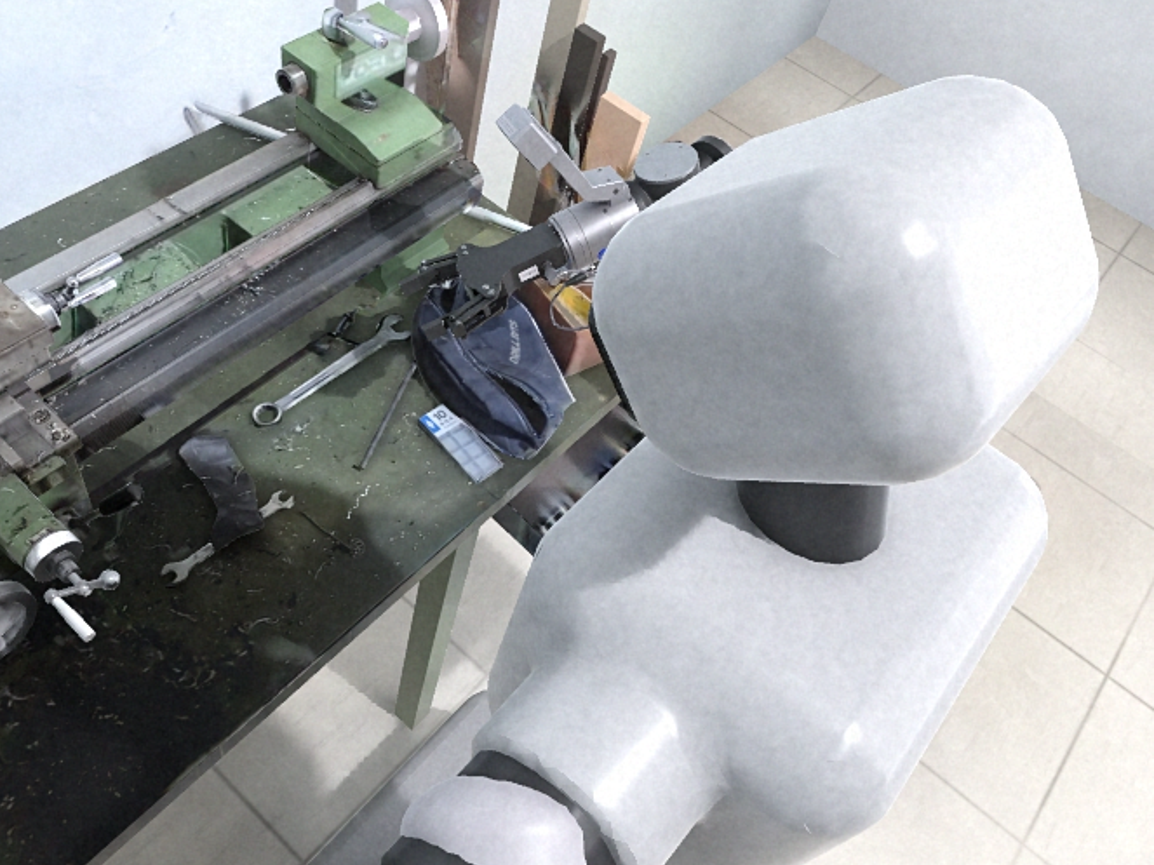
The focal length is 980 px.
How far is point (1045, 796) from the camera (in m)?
1.770
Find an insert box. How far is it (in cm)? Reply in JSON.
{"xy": [460, 444], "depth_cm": 104.2}
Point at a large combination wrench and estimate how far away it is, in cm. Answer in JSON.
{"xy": [352, 357], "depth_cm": 109.3}
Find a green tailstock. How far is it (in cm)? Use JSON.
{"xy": [378, 119], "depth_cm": 100.0}
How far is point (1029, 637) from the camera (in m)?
1.960
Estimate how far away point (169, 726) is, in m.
0.840
